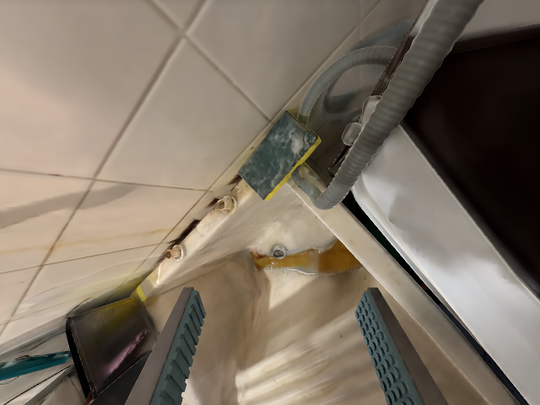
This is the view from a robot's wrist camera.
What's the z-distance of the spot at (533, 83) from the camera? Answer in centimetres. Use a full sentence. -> Along the camera's viewing axis, the spot at (533, 83) is 10.0 cm out.
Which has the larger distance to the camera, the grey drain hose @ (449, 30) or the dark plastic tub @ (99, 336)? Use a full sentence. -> In this photo, of the grey drain hose @ (449, 30) and the dark plastic tub @ (99, 336), the more distant one is the dark plastic tub.
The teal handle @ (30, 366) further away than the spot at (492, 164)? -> yes
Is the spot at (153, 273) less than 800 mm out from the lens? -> yes
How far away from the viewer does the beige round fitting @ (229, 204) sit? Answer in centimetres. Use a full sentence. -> The beige round fitting @ (229, 204) has a depth from the camera of 33.0 cm.
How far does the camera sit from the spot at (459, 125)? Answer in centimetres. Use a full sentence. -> Seen from the camera, the spot at (459, 125) lies at a depth of 11.2 cm.
